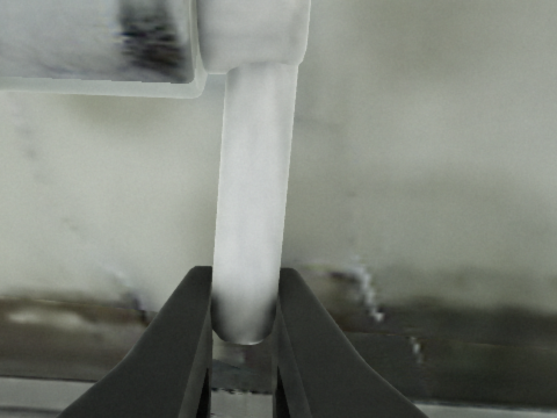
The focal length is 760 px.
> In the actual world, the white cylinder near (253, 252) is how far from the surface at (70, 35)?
3.5 cm
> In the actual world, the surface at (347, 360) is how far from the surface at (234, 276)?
2.3 cm
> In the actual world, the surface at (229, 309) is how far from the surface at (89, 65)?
3.6 cm
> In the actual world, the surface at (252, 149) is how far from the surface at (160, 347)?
2.7 cm
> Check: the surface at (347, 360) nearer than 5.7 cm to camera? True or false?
false
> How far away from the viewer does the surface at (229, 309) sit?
10.0 cm
